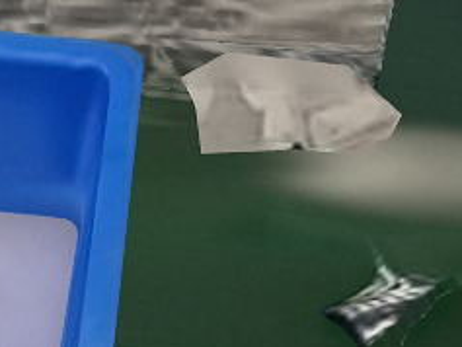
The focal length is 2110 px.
Q: How far does the camera sit from the off-white scrap in m?
A: 1.26 meters
Q: How much does the off-white scrap measure along its longest side in m?
A: 0.11 meters
Q: How about the off-white scrap, does it exceed 0.02 meters across?
A: yes
